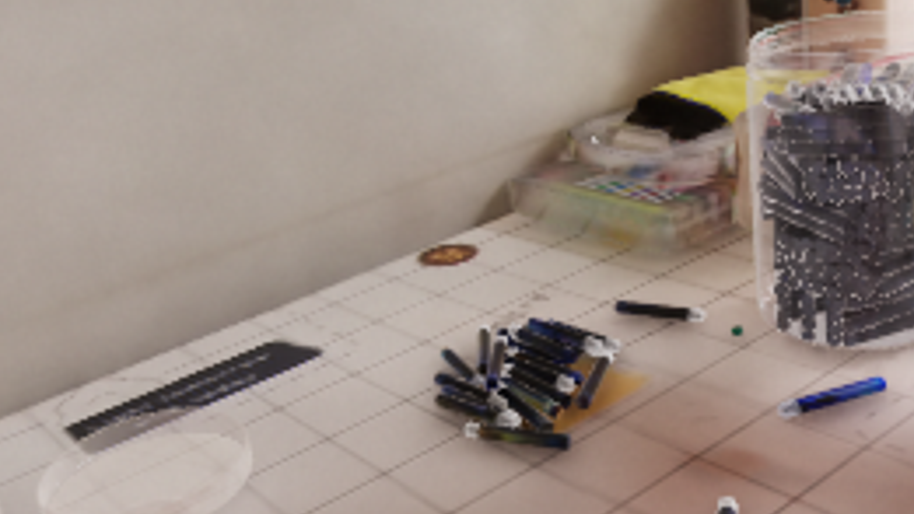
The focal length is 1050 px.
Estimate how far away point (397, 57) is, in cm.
70.5
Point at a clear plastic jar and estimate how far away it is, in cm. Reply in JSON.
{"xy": [887, 117], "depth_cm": 46.5}
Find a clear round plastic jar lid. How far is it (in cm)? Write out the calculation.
Location: (152, 477)
Edges: (42, 512), (248, 443)
Size in pixels = sqrt((248 - 42)**2 + (512 - 443)**2) = 217 px
True size ~ 9.9 cm
Depth = focal length * true size / size in pixels = 1050 * 9.9 / 217 = 47.9 cm
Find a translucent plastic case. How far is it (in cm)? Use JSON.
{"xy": [646, 159], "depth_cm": 71.4}
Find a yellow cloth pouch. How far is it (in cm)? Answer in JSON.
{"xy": [716, 99], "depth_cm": 74.9}
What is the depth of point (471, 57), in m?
0.743
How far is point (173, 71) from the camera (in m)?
0.611
